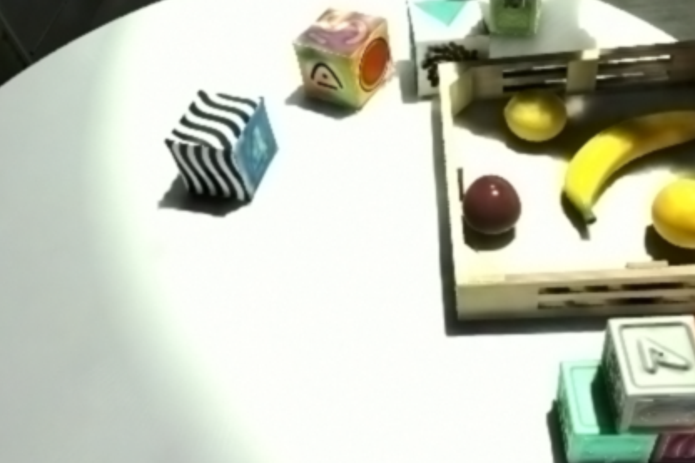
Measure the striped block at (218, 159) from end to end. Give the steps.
Actual span: about 10.6 cm
Edge pixels: (213, 195), (229, 95)
Span in pixels = sqrt((229 - 213)^2 + (195 - 95)^2) = 101 px
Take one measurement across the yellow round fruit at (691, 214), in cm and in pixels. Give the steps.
Actual span: about 5.4 cm
Edge pixels: (691, 180), (691, 247)
Span in pixels = 247 - 180 = 67 px
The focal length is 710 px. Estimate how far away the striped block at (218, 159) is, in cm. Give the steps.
Distance from the camera = focal length * actual span / span in pixels = 710 * 10.6 / 101 = 74.5 cm
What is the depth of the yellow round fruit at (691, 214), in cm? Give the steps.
Distance from the camera = focal length * actual span / span in pixels = 710 * 5.4 / 67 = 57.2 cm
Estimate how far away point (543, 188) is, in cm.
68.1
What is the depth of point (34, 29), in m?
1.76
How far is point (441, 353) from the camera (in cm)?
58.4
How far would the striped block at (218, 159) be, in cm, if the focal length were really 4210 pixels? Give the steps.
Distance from the camera = focal length * actual span / span in pixels = 4210 * 10.6 / 101 = 441.8 cm
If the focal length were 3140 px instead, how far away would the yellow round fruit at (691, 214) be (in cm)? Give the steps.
Distance from the camera = focal length * actual span / span in pixels = 3140 * 5.4 / 67 = 253.1 cm
